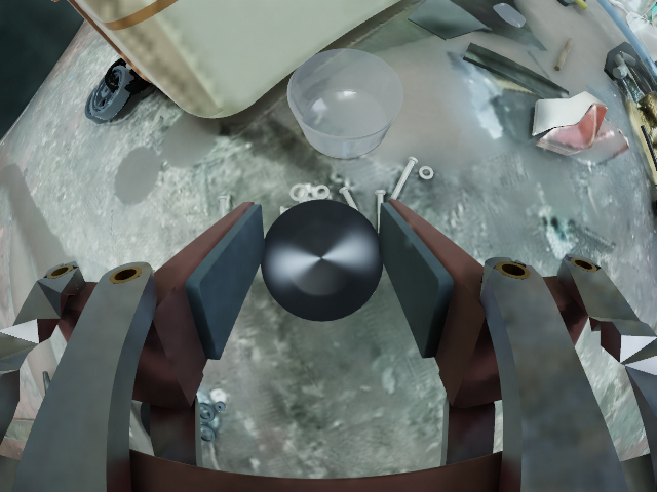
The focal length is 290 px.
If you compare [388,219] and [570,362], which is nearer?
[570,362]

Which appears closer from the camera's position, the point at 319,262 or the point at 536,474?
the point at 536,474

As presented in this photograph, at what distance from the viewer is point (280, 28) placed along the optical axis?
134mm

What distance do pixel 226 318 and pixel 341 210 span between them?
6.3cm

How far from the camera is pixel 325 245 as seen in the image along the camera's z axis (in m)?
0.107

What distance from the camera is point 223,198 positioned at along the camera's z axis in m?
0.185

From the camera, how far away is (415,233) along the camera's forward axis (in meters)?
0.072

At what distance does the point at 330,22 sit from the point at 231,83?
3.24 inches

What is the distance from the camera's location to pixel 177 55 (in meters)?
0.104

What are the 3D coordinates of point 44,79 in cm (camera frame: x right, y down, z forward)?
(-40.5, -23.8, 22.3)

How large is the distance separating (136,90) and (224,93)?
0.120 m

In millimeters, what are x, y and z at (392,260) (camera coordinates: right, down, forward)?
(19, 4, 86)

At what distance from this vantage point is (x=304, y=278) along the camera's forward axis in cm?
10.5

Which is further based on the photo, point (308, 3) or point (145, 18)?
point (308, 3)

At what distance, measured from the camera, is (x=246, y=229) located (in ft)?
0.274

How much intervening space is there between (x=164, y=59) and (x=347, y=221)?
117mm

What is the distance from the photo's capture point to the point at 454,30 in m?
0.198

